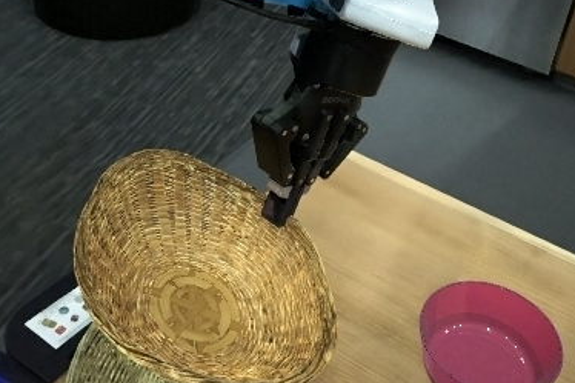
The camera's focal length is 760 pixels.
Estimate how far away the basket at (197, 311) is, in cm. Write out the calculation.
True size: about 21.0 cm
Edges: (80, 218), (336, 346)
Size in pixels = sqrt((336 - 80)^2 + (346 - 218)^2) = 286 px
Distance = focal length * true size / size in pixels = 760 * 21.0 / 286 = 55.8 cm
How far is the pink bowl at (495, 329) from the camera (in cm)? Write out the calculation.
True size: about 11.9 cm
Edges: (422, 349), (562, 349)
Size in pixels = 562 - 422 = 140 px
Distance = focal length * true size / size in pixels = 760 * 11.9 / 140 = 64.6 cm
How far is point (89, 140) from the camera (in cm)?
246.7
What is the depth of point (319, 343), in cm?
52.7
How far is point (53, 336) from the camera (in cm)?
120.4
